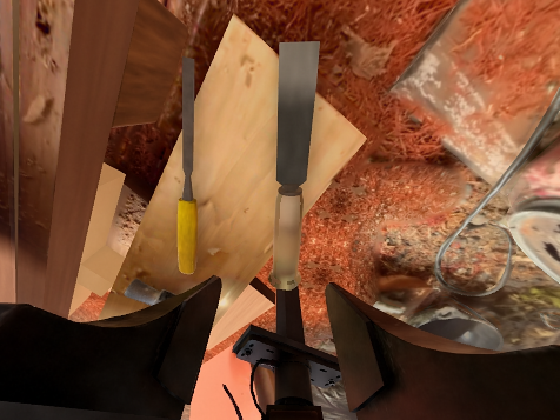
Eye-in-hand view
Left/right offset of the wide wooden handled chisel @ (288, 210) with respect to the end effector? Approximately 1.6 centimeters right.
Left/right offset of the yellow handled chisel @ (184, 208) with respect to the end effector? Approximately 10.3 centimeters left.
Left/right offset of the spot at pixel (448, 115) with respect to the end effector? Approximately 28.8 centimeters right.
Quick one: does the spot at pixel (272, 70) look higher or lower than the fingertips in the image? In the image, the spot at pixel (272, 70) appears higher than the fingertips.
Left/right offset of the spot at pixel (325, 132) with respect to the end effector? Approximately 4.7 centimeters right.
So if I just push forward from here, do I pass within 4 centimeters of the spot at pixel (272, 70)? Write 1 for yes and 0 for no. 0
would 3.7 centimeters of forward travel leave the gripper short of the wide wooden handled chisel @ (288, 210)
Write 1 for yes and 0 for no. 1
